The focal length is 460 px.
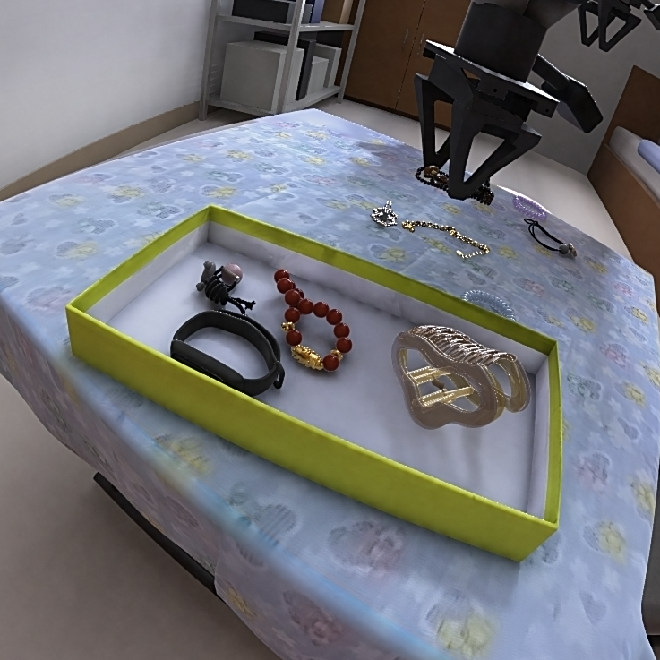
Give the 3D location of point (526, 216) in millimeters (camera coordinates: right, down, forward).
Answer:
(263, -153, 570)

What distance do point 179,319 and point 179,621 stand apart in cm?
50.5

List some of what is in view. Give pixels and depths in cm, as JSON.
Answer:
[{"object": "red bead bracelet", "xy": [342, 333], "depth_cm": 28.9}, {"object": "black fitness band", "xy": [241, 329], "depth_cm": 28.4}, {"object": "grey bear hair tie", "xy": [215, 288], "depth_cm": 29.7}]

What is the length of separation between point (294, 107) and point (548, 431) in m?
2.166

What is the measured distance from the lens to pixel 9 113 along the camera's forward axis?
1.014 meters

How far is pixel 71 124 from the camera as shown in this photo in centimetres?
128.7

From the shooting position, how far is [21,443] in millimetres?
679

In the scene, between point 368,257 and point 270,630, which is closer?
point 270,630

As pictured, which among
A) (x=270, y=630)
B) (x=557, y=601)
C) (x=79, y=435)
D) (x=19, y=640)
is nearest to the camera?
(x=557, y=601)

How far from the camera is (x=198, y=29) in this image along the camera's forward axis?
1702 mm

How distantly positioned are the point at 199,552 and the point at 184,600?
16.46 inches

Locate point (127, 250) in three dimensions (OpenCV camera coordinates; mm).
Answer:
(-159, -63, 337)

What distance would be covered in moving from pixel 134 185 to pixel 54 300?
185 mm

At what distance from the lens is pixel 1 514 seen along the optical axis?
57.5cm

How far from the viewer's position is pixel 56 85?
1142mm

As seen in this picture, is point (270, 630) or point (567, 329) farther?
point (567, 329)

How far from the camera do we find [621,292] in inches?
18.77

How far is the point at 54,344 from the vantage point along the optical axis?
25.3 cm
